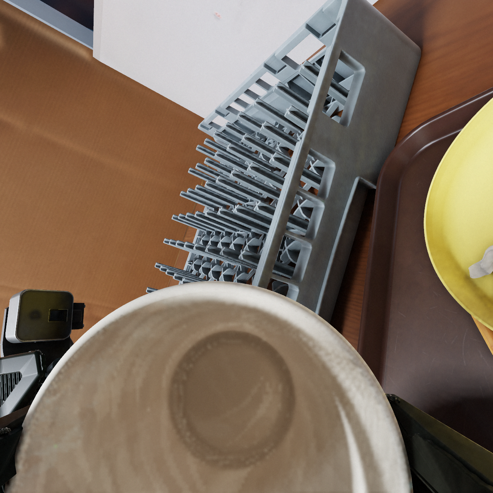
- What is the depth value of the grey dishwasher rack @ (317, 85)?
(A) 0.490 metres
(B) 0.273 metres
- (B) 0.273 metres
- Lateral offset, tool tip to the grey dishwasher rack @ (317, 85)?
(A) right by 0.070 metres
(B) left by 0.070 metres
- (A) right by 0.070 metres
